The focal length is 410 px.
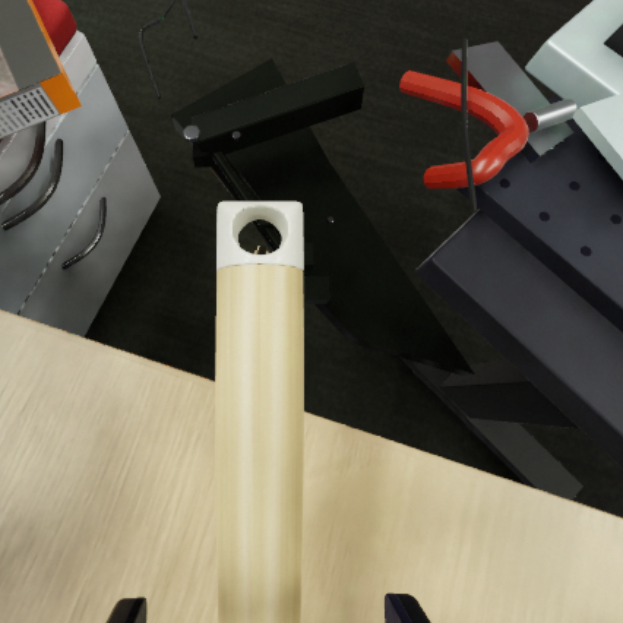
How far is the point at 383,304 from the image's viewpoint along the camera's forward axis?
1.050 feet

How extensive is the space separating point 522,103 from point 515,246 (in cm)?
7.3

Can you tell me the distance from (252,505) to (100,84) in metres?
0.65

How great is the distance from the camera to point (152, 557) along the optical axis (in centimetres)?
16.8

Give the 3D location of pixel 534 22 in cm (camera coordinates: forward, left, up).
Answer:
(120.6, -60.6, 82.1)

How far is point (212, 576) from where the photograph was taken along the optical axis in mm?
170

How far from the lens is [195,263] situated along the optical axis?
93.1 cm

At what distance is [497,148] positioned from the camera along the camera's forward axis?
20.1 cm

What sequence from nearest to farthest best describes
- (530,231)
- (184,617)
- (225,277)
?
(225,277) → (184,617) → (530,231)

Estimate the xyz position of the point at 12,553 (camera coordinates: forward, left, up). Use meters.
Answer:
(0.160, 0.124, -0.098)

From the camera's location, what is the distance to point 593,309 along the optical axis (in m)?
0.23

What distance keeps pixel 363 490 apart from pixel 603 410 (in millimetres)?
118

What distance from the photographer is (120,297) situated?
89.0 centimetres

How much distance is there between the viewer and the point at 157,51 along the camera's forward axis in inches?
40.49

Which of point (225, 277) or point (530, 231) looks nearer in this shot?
point (225, 277)

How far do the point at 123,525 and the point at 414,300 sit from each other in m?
0.24

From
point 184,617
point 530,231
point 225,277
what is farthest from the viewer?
point 530,231

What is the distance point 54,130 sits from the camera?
1.607 feet

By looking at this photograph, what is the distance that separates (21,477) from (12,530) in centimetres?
2.0

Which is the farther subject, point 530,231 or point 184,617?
point 530,231

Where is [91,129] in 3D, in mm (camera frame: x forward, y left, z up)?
(561, 338, 278)

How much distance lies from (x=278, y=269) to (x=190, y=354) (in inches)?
33.01
